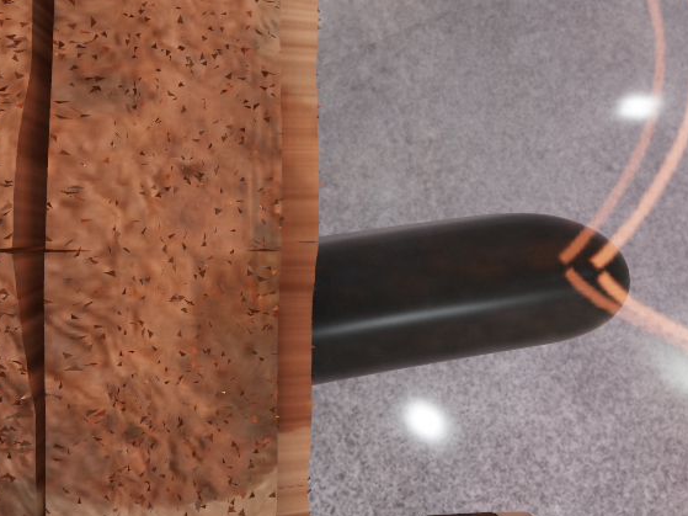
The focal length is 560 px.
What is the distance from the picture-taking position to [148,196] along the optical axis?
0.081 meters

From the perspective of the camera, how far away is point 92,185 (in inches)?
3.11

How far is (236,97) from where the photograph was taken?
8.7 cm

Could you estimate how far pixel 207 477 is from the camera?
0.301ft

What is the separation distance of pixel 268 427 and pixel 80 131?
5.9cm

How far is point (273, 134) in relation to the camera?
0.307 feet

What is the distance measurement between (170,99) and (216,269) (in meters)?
0.028

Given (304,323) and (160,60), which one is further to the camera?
(304,323)

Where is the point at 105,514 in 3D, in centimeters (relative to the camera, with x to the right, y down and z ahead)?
(-3.9, 4.0, 8.7)

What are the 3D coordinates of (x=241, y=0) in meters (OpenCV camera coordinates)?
(-0.017, -0.043, 0.087)

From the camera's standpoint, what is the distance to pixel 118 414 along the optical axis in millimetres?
86

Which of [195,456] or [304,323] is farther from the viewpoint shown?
[304,323]

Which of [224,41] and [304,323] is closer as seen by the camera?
[224,41]

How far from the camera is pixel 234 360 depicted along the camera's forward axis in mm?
91

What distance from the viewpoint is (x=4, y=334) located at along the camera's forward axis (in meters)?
0.082

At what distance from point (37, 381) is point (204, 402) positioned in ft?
0.092

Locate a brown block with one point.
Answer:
[197, 37]
